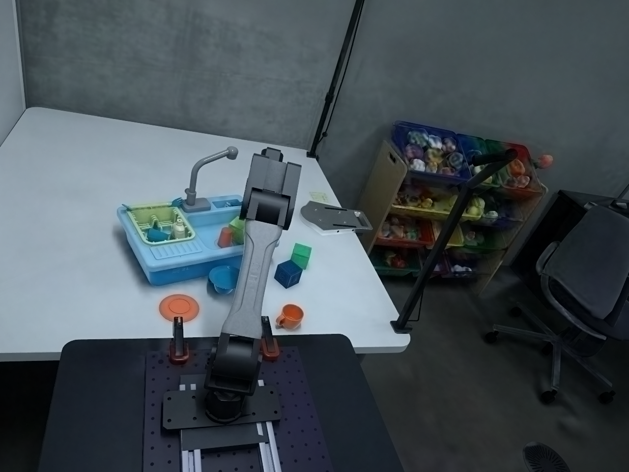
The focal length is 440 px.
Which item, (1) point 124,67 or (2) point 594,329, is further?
(2) point 594,329

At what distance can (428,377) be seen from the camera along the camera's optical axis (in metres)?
2.05

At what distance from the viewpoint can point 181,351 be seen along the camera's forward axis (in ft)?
2.72

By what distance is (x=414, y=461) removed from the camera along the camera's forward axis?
167.4cm

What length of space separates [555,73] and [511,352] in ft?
4.88

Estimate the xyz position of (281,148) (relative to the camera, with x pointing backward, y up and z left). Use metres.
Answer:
(-2.070, 0.417, 0.155)

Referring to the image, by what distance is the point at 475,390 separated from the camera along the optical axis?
6.784 ft

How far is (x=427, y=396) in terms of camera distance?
1.96 metres

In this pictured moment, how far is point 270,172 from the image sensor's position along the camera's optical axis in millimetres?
812

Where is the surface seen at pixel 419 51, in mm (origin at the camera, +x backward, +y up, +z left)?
(-1996, 843, -483)

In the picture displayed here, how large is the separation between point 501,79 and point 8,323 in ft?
7.41

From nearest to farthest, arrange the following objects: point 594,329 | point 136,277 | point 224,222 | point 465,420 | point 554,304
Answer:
1. point 136,277
2. point 224,222
3. point 465,420
4. point 594,329
5. point 554,304

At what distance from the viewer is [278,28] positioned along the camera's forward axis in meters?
1.77

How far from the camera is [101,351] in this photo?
32.09 inches

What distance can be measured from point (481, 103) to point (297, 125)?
3.212ft

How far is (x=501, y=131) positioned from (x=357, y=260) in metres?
1.42

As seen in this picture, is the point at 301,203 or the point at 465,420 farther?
the point at 465,420
